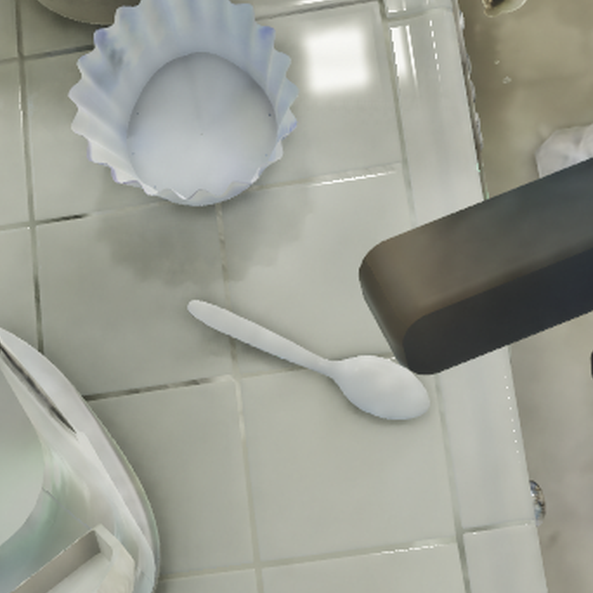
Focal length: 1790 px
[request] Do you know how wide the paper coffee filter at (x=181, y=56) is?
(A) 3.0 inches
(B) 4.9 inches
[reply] B
